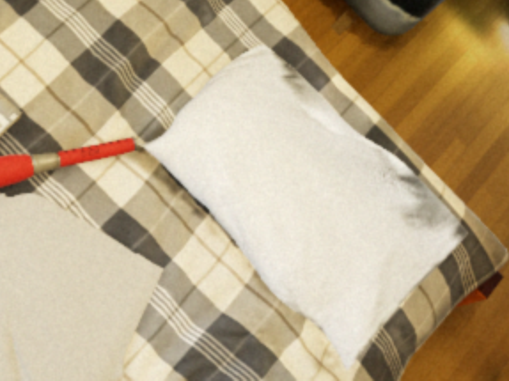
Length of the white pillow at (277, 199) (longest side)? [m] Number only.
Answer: 0.62
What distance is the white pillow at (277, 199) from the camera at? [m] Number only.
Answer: 1.64
